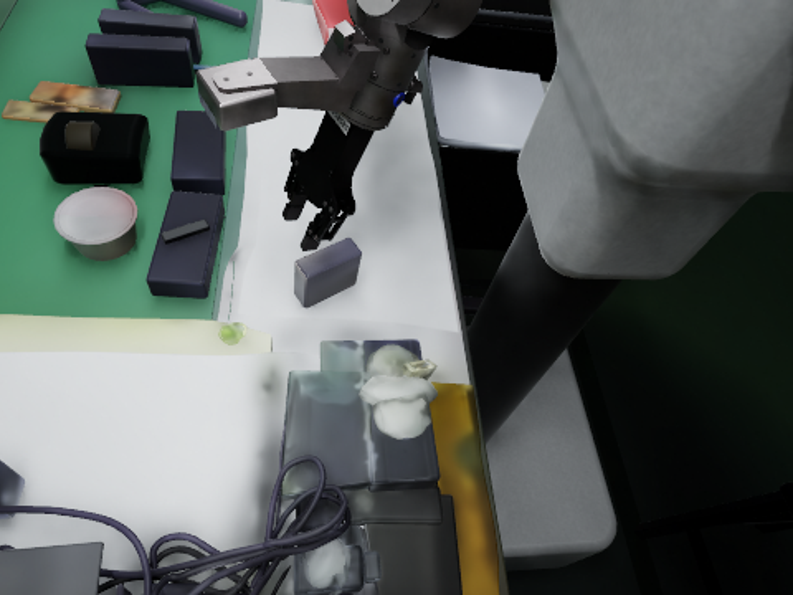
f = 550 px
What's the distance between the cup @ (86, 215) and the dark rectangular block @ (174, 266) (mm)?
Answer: 121
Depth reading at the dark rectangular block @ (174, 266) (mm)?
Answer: 606
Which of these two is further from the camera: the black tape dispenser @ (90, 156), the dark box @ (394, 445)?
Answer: black tape dispenser
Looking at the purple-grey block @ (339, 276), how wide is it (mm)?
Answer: 84
